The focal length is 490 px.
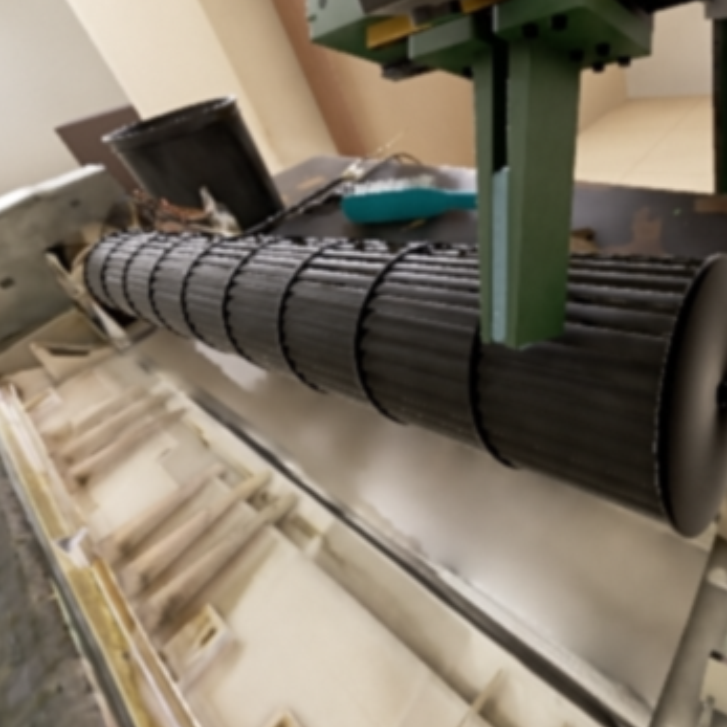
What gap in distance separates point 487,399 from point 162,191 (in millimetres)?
735

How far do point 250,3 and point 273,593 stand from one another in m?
1.764

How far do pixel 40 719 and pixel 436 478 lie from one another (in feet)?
0.657

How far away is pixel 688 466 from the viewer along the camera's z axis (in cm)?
12.8

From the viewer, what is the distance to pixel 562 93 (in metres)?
0.110

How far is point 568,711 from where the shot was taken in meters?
0.217

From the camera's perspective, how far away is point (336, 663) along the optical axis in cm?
27.5

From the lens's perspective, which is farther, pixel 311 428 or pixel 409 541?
pixel 311 428

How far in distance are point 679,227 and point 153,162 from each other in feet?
2.264

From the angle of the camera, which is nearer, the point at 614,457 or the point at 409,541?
the point at 614,457

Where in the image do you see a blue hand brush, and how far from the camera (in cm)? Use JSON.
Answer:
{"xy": [417, 202], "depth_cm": 64.7}

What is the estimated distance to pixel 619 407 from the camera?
4.95 inches

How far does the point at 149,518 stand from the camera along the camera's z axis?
41.2 cm

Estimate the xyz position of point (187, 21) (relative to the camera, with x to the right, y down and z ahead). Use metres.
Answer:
(-0.505, -1.091, 1.621)

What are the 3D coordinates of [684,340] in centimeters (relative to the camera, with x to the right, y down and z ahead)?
(8.6, -0.5, 11.2)

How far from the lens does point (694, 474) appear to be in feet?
0.434

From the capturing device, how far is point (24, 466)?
472 mm

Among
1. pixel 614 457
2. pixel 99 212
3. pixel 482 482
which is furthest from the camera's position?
pixel 99 212
